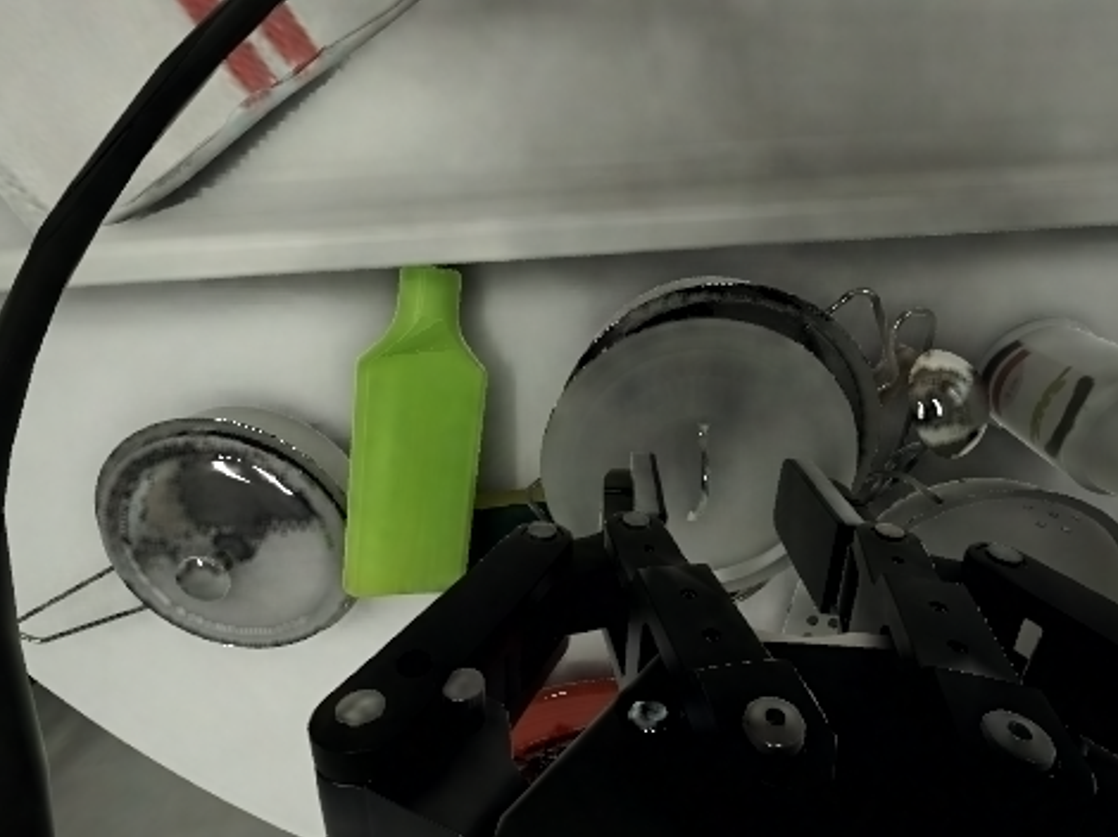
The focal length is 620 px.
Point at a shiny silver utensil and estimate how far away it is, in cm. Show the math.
Position in the image: (936, 384)
Edges: (911, 409), (984, 430)
Size in the image = √((984 - 911)² + (430 - 409)²) = 76 px
Real size ≈ 2.6 cm
Depth = focal length × real size / size in the image = 620 × 2.6 / 76 = 21.2 cm
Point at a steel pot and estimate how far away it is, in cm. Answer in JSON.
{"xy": [864, 393], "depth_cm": 18.7}
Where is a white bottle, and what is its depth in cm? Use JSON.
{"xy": [1109, 395], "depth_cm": 17.0}
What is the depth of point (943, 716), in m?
0.071
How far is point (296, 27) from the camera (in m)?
0.174
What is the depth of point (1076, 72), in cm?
17.7
